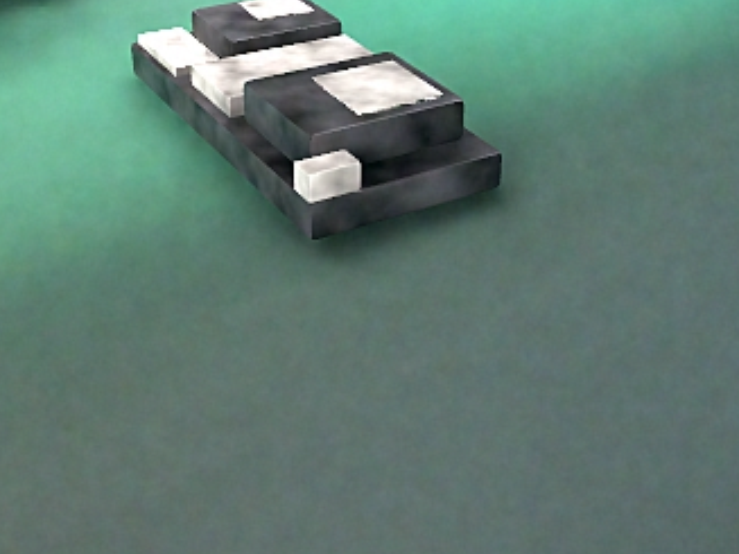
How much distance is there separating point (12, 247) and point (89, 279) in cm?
1.8

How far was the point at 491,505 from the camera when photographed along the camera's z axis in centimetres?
15.4

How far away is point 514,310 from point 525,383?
0.062 feet

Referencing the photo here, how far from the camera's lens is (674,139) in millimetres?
244

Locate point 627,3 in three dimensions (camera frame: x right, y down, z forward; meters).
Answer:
(0.067, -0.072, 0.312)

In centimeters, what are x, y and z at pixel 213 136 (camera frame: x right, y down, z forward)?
(-3.0, -2.7, 23.5)

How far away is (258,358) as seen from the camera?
0.181m

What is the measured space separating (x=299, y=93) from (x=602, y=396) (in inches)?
3.28

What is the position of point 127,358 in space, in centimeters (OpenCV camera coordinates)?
(-3.5, 1.2, 18.1)

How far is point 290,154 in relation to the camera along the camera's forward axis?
0.214 m

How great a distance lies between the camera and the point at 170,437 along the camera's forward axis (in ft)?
0.545

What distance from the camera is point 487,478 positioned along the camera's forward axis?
0.158 m

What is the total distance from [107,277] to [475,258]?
0.060 metres

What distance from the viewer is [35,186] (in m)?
0.226

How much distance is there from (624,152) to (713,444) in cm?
8.9

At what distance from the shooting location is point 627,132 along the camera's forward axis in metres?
0.246

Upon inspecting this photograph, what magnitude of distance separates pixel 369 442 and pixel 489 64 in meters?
0.135

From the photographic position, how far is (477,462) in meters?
0.161
